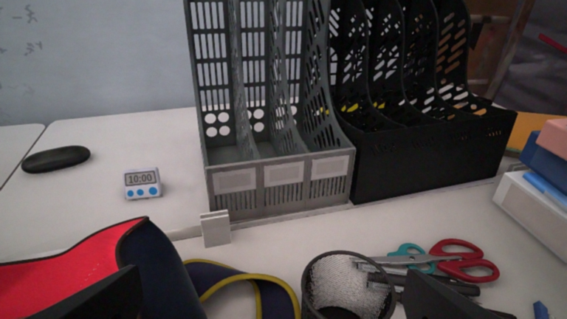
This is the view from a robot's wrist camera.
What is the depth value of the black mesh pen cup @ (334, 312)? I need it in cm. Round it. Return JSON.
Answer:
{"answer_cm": 39}
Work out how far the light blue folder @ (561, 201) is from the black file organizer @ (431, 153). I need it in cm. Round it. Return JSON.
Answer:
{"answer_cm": 19}
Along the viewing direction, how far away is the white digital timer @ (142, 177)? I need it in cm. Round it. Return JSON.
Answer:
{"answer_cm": 56}
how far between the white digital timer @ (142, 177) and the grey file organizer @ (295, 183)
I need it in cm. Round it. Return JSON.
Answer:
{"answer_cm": 27}
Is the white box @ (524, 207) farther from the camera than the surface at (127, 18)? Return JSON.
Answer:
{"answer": false}
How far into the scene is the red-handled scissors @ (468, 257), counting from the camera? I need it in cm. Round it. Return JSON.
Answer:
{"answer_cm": 45}
